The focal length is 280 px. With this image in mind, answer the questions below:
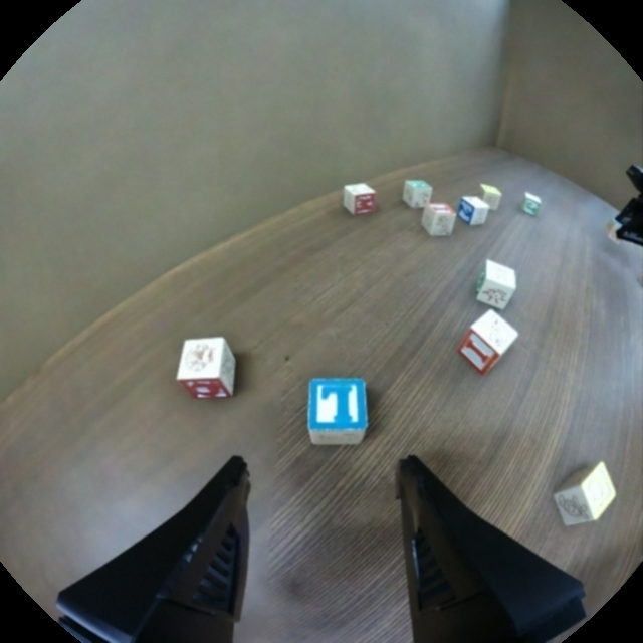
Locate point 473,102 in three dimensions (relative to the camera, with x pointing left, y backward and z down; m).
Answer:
(-0.422, -0.512, -0.605)

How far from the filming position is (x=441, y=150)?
534mm

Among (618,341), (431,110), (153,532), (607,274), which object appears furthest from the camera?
(431,110)

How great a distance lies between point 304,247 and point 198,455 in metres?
0.221

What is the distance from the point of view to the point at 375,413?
6.62 inches

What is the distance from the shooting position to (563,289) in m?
0.241

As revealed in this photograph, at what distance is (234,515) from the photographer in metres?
0.068

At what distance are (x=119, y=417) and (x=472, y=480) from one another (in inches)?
9.87

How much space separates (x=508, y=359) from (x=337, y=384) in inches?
5.86

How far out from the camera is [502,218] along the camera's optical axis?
1.128 ft

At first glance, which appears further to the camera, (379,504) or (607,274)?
(607,274)

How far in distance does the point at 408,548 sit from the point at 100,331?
30.2cm

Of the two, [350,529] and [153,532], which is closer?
[153,532]

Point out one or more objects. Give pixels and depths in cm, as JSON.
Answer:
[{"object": "white block", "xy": [491, 340], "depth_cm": 16.5}]

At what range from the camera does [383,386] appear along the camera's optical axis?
0.181 meters

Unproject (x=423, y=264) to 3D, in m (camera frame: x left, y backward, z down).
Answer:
(-0.104, -0.264, -0.058)

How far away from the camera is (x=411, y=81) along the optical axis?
33.8cm

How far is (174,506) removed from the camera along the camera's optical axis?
12.6cm
